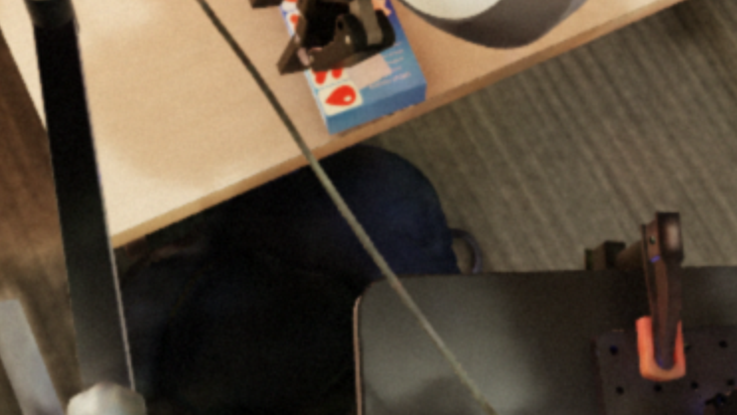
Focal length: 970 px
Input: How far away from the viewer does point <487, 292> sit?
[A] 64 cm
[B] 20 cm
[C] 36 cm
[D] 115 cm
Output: A
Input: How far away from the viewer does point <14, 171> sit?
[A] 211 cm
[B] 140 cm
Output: B
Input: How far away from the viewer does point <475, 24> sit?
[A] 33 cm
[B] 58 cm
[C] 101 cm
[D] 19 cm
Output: A
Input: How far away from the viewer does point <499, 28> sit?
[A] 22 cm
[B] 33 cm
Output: B
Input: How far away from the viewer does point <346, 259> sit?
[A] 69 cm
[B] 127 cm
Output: B
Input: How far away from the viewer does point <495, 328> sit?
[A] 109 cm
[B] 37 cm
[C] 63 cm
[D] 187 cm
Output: C
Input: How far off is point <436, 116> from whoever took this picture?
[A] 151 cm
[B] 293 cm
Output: A
